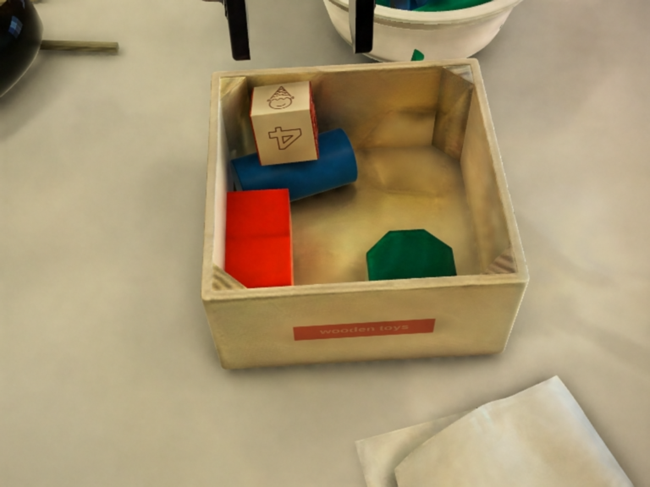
> depth from camera for the letter block at (289,123)
Give it in m.
About 0.371 metres.
> depth from camera for the wooden chopstick at (79,44)
Give it in m.
About 0.484 metres.
> depth from camera for the point at (389,462)
Give it in m.
About 0.333 metres.
